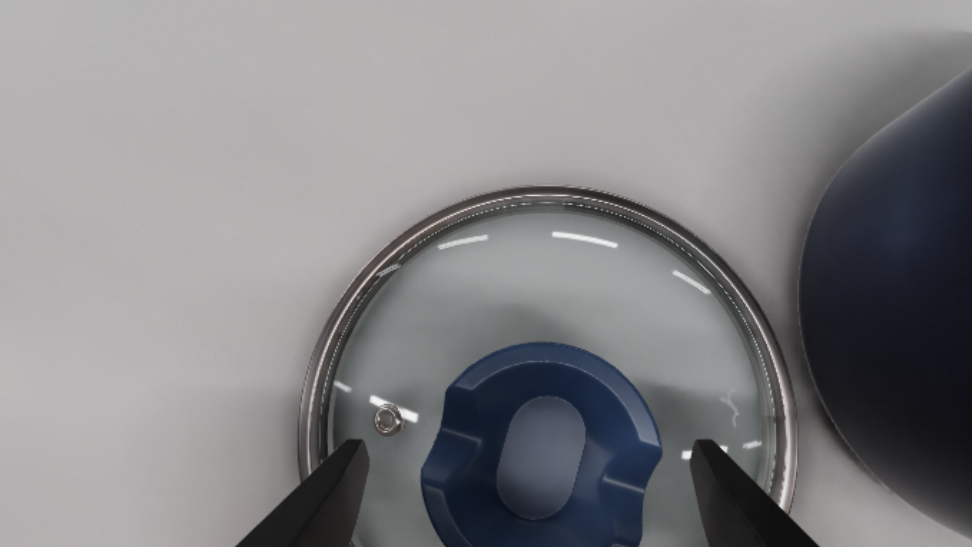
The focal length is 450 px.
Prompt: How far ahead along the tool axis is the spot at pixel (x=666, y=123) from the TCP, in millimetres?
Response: 105mm.

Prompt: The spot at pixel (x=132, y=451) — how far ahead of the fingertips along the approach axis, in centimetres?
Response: 3cm.

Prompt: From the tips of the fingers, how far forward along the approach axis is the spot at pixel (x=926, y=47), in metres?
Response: 0.12m.

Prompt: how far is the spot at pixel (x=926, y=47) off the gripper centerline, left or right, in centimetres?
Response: 16cm to the right.

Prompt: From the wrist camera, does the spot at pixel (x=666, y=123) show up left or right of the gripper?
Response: Right.

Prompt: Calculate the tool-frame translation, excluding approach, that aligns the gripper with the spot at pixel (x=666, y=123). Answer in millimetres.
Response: 53mm to the right; 64mm up.

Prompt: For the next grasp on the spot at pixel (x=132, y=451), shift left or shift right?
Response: Left.

